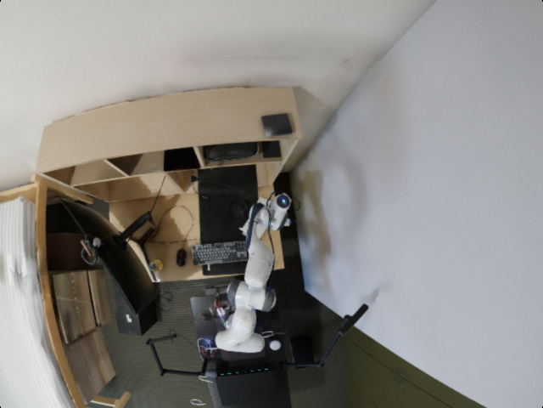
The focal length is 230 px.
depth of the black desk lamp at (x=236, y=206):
5.0 ft
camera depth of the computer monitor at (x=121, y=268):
3.1 ft
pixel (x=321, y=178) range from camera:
5.2 ft
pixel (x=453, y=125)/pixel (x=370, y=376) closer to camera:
pixel (x=453, y=125)
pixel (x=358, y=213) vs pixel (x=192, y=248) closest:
pixel (x=358, y=213)
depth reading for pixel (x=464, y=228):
1.8 ft
